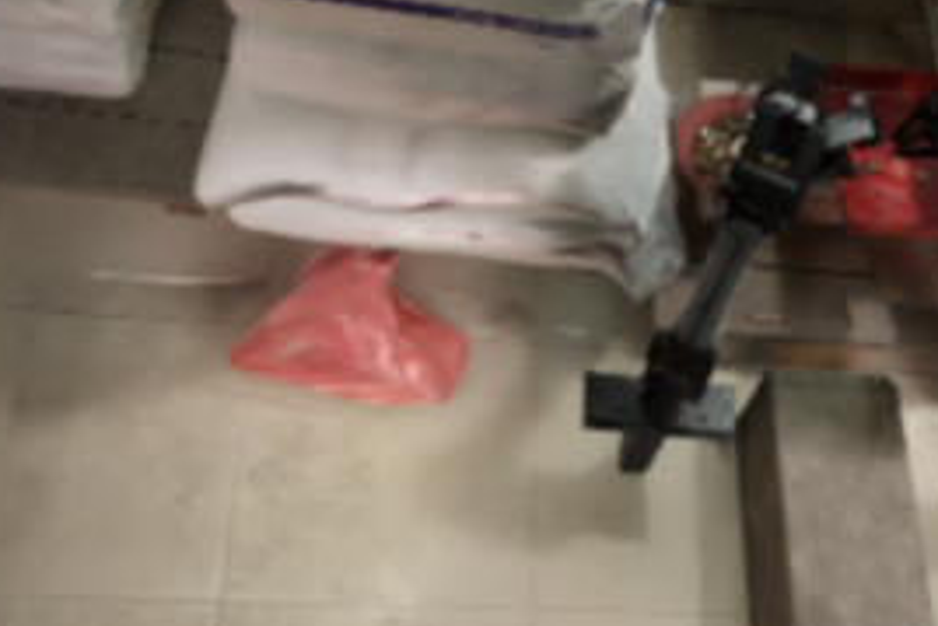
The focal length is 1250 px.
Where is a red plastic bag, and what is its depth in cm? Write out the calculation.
Position in the image: (351, 299)
Edge pixels: (276, 301), (468, 349)
Span in pixels = sqrt((468 - 276)^2 + (349 - 301)^2) = 198 px
Physical span: about 28.7 cm
Distance from the camera = focal length * physical span / span in pixels = 1250 * 28.7 / 198 = 181.2 cm
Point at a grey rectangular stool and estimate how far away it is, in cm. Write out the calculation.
Position in the image: (841, 550)
Edge pixels: (742, 529), (916, 515)
Span in pixels = sqrt((916 - 742)^2 + (529 - 515)^2) = 175 px
Physical span: about 25.1 cm
Distance from the camera = focal length * physical span / span in pixels = 1250 * 25.1 / 175 = 179.3 cm
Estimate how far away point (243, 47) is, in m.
1.572
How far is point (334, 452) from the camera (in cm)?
178.4
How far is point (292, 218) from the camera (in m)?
1.780
